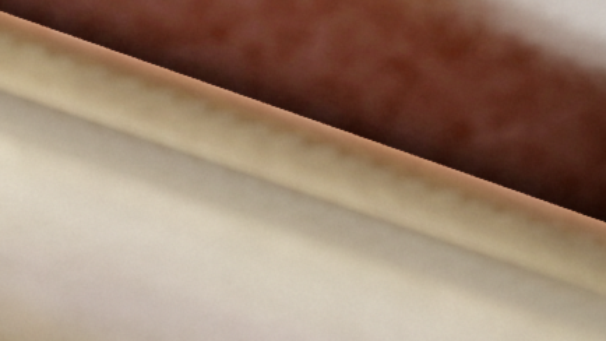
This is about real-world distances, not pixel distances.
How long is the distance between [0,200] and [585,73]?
0.142 ft

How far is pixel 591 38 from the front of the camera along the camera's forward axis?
0.346 feet

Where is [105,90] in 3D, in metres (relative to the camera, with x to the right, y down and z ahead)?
(-0.010, -0.004, 0.085)

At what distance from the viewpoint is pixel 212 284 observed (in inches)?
3.20

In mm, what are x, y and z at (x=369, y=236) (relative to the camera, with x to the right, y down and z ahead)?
(3, 3, 86)

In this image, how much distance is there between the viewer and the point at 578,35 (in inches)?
4.15

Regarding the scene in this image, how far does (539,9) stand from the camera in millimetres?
104

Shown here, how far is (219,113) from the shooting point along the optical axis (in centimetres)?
8.8

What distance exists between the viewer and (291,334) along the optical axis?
0.269 ft

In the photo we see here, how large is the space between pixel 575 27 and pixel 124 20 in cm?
2.8

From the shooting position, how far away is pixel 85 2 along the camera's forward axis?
10.1 cm

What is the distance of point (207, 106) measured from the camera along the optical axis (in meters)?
0.088

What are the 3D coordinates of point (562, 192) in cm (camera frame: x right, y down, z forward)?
(1.7, 0.1, 11.1)

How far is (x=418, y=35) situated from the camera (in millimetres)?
104
